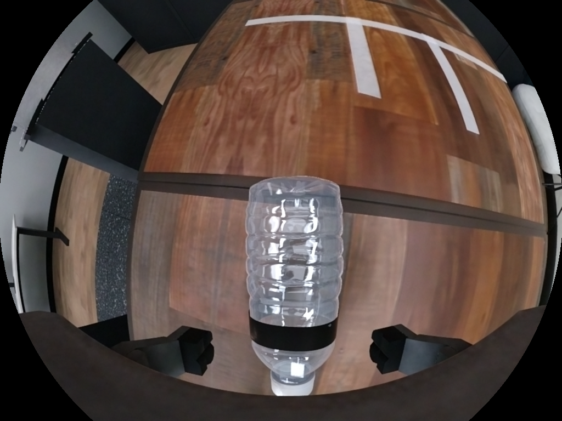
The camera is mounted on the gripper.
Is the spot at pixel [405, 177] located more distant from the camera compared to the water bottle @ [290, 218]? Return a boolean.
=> True
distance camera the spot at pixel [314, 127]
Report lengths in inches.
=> Roughly 6.5 in from the viewpoint.
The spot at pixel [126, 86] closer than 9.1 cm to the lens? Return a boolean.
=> False
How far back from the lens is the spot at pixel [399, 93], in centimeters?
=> The spot at pixel [399, 93] sits about 15.7 cm away.
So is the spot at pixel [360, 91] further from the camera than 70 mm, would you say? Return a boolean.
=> True
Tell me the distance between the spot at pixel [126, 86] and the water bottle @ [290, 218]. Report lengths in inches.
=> ~13.5 in
